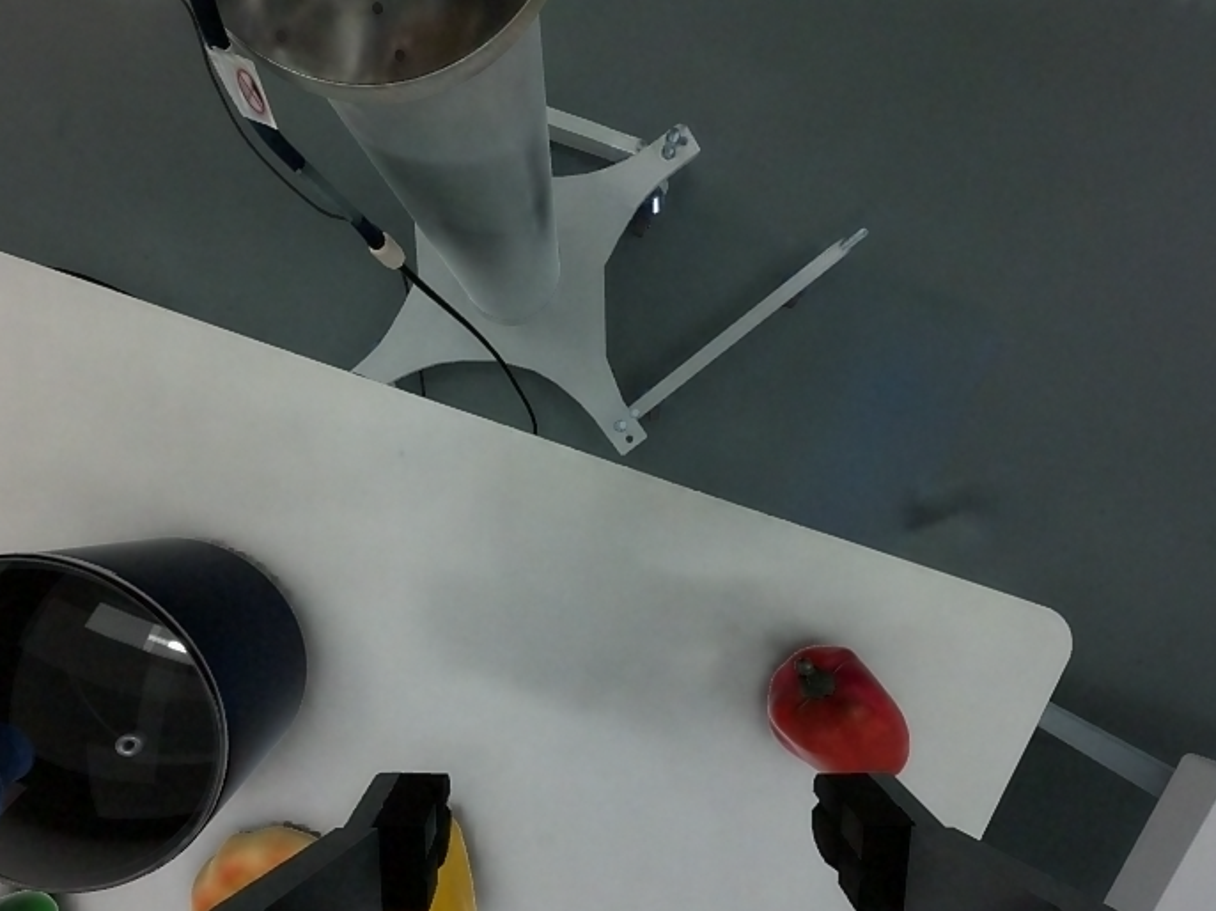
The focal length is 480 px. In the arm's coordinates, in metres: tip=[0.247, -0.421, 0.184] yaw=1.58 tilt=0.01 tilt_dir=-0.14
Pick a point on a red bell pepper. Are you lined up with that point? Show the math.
Red bell pepper: at (851, 706)
Spot straight below the gripper: (593, 566)
Gap right in the image ≈ 0.135 m
Gap up in the image ≈ -0.062 m
Image right, in the arm's axes = (cos(yaw), sin(yaw)) = (cos(1.58), sin(1.58)) = (-0.009, 1.000)
Image up, in the arm's axes = (-sin(yaw), cos(yaw)) = (-1.000, -0.009)
Move = gap right × image right + gap up × image up = 0.135 × (-0.009, 1.000) + (-0.062) × (-1.000, -0.009) = (0.061, 0.136) m
Target = tip + move = (0.247, -0.421) + (0.061, 0.136) = (0.308, -0.285) m
Distance to move = √(0.061² + 0.136²) = 0.149 m
Lined up (within 0.02 m)? 0.149 ≥ 0.02, so no
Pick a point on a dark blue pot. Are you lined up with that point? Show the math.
Dark blue pot: at (265, 649)
Spot straight below the gripper: (593, 566)
Gap right in the image ≈ -0.183 m
Gap up in the image ≈ -0.035 m
Image right, in the arm's axes = (cos(yaw), sin(yaw)) = (cos(1.58), sin(1.58)) = (-0.009, 1.000)
Image up, in the arm's axes = (-sin(yaw), cos(yaw)) = (-1.000, -0.009)
Move = gap right × image right + gap up × image up = -0.183 × (-0.009, 1.000) + (-0.035) × (-1.000, -0.009) = (0.037, -0.183) m
Target = tip + move = (0.247, -0.421) + (0.037, -0.183) = (0.284, -0.604) m
Distance to move = √(0.037² + (-0.183)²) = 0.187 m
Lined up (within 0.02 m)? 0.187 ≥ 0.02, so no
